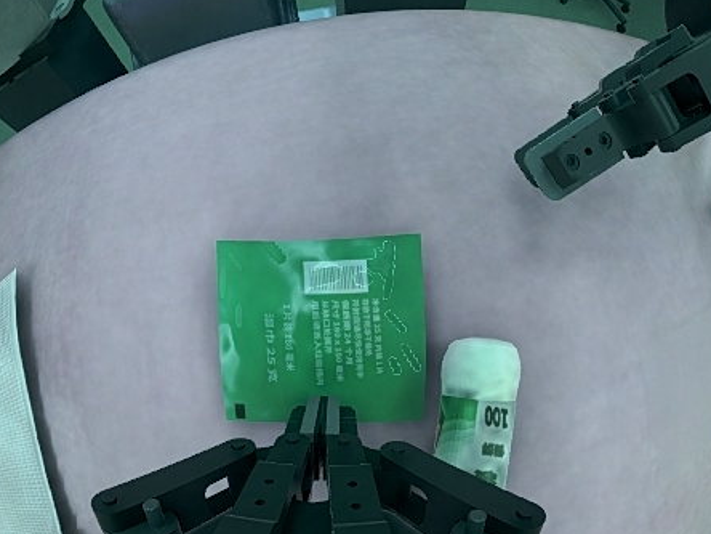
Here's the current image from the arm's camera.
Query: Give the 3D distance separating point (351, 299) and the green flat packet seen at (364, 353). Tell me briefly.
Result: Close to 0.025 metres.
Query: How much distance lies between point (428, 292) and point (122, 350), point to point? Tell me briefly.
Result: Close to 0.175 metres.
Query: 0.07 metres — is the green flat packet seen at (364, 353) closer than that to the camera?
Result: No.
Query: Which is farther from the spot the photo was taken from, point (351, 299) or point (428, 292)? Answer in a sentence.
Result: That would be point (428, 292).
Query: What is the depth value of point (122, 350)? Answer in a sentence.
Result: It's 0.173 metres away.
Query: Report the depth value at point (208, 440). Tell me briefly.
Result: 0.159 metres or so.
